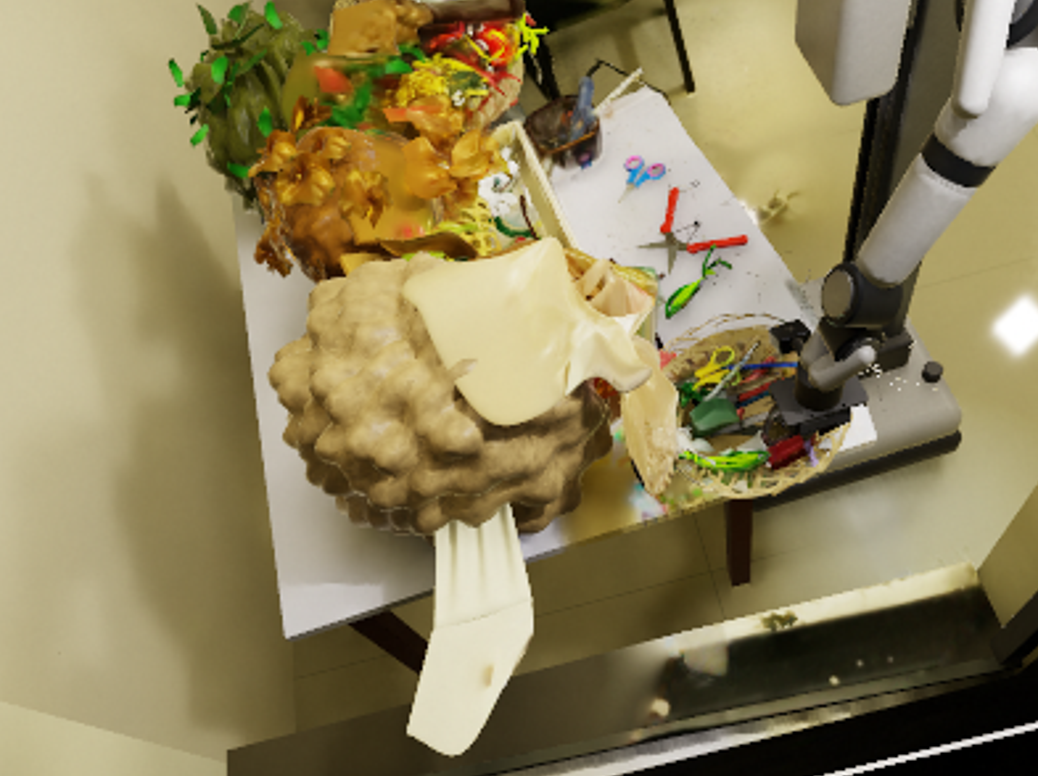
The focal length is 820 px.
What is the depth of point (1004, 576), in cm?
103.2
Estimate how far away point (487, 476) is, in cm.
96.8
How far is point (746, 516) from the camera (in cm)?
148.7
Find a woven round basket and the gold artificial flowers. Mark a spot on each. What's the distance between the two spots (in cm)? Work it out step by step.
Woven round basket: at (695, 355), depth ~ 121.1 cm
Gold artificial flowers: at (307, 217), depth ~ 117.2 cm
Offset in the image plane ~ 59.0 cm
Depth offset = 121.1 - 117.2 = 3.9 cm
Distance = sqrt(offset in the image plane**2 + depth offset**2) = sqrt(59.0**2 + 3.9**2) = 59.1 cm
